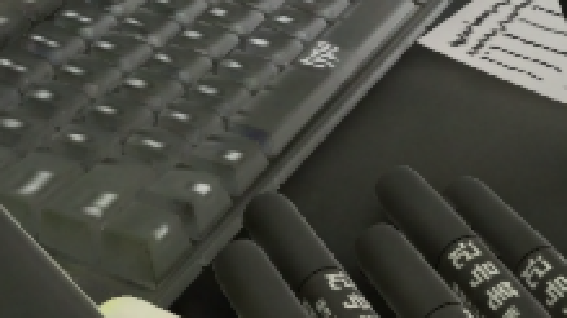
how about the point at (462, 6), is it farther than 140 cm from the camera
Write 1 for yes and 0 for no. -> 0
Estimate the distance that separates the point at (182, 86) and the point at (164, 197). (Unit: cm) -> about 6.7 cm
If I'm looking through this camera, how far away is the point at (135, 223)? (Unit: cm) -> about 40.5 cm
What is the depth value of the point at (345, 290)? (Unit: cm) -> about 39.5 cm
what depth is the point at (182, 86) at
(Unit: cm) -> about 47.8 cm
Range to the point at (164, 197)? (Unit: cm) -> about 41.9 cm
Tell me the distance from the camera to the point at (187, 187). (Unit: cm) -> about 42.4 cm
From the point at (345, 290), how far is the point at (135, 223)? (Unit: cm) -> about 5.8 cm
